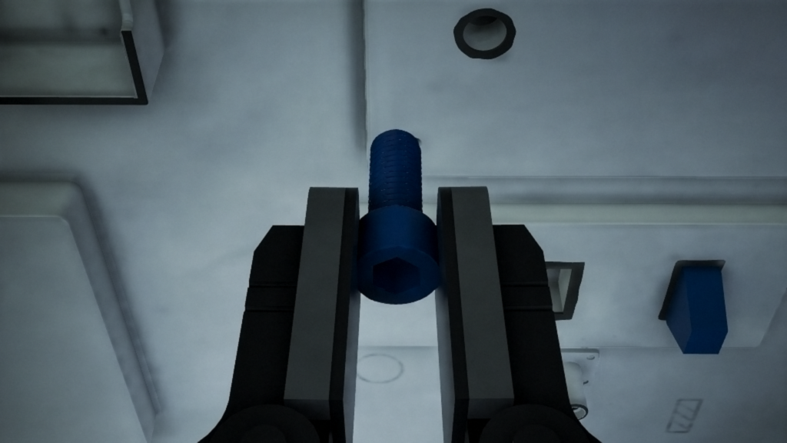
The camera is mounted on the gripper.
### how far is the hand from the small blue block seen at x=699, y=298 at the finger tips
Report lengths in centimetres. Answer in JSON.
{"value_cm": 12.6}

